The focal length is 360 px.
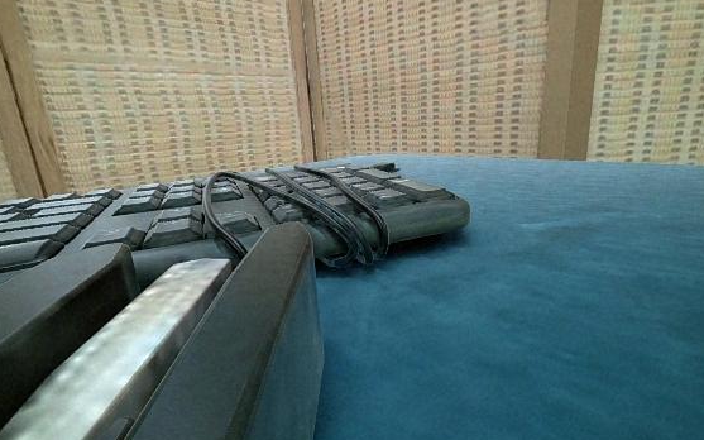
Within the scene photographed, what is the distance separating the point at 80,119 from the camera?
549 mm

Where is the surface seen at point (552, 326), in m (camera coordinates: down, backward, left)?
(0.026, -0.090, -0.049)

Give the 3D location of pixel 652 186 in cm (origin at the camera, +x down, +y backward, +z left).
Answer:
(-2.0, -23.1, -18.4)

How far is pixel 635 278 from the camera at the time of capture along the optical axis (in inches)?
4.43

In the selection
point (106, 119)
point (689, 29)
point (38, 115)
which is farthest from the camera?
point (106, 119)

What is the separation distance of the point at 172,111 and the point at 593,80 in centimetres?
64.6

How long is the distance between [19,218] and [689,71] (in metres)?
0.697

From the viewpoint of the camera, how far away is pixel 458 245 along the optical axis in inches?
5.82

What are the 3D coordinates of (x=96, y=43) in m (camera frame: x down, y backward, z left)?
(-0.273, -0.547, 0.396)

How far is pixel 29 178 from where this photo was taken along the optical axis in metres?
0.518

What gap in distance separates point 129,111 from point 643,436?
0.708 meters

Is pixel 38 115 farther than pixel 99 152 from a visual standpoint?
No

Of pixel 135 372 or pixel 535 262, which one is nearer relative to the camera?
pixel 135 372

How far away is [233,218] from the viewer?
129mm

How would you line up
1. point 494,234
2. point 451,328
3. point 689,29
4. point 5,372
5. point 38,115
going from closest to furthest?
point 5,372
point 451,328
point 494,234
point 689,29
point 38,115

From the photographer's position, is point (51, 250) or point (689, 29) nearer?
point (51, 250)

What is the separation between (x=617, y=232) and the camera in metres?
0.154

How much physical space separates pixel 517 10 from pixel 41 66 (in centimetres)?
67.8

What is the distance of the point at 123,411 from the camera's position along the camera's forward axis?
0.044 m

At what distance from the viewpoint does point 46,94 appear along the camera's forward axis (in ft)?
1.699

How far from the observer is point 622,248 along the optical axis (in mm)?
136

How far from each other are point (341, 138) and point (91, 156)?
45.5 cm

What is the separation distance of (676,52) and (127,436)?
2.183 feet
